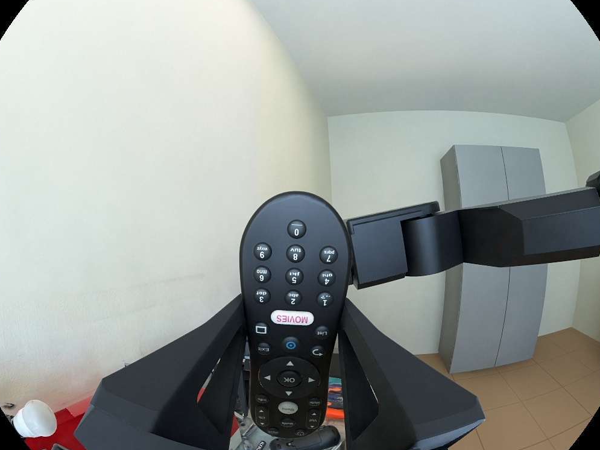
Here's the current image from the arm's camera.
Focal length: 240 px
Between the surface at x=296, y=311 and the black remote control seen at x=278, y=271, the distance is 0.019m.
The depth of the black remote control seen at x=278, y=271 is 0.094m.
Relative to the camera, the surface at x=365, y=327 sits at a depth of 0.075m.
